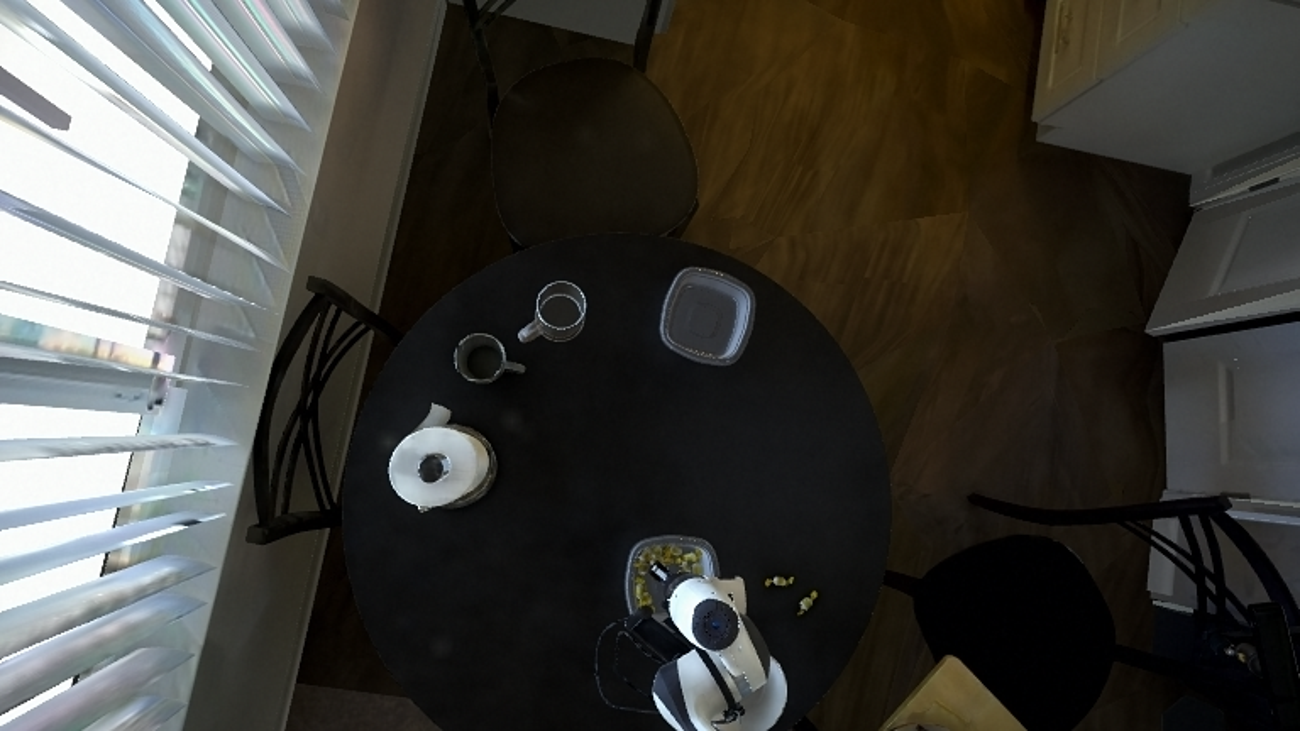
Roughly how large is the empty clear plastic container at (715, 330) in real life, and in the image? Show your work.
True size ≈ 17.9 cm
Opposite edges: (663, 301), (751, 331)
Size in the image = √((751 − 663)² + (331 − 301)²) = 93 px
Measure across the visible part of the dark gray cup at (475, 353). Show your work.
True size ≈ 9.4 cm
Opposite edges: (462, 340), (499, 377)
Size in the image = √((499 − 462)² + (377 − 340)²) = 52 px
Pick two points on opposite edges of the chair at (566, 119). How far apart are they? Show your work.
True size ≈ 43.5 cm
Opposite edges: (489, 132), (669, 102)
Size in the image = √((669 − 489)² + (132 − 102)²) = 182 px
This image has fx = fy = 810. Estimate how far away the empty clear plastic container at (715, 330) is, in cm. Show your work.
Distance = focal length × true size ÷ size in the image = 810 × 17.9 ÷ 93 = 155.9 cm
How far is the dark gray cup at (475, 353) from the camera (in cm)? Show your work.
Distance = focal length × true size ÷ size in the image = 810 × 9.4 ÷ 52 = 146.4 cm
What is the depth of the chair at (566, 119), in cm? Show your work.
Distance = focal length × true size ÷ size in the image = 810 × 43.5 ÷ 182 = 193.6 cm
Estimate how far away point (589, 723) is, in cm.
150.1
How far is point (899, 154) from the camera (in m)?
2.50
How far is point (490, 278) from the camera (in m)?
1.55
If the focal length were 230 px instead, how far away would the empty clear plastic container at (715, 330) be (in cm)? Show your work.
Distance = focal length × true size ÷ size in the image = 230 × 17.9 ÷ 93 = 44.3 cm
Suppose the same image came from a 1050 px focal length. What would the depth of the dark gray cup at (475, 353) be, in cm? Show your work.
Distance = focal length × true size ÷ size in the image = 1050 × 9.4 ÷ 52 = 189.8 cm
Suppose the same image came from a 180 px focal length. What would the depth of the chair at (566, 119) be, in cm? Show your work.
Distance = focal length × true size ÷ size in the image = 180 × 43.5 ÷ 182 = 43.0 cm
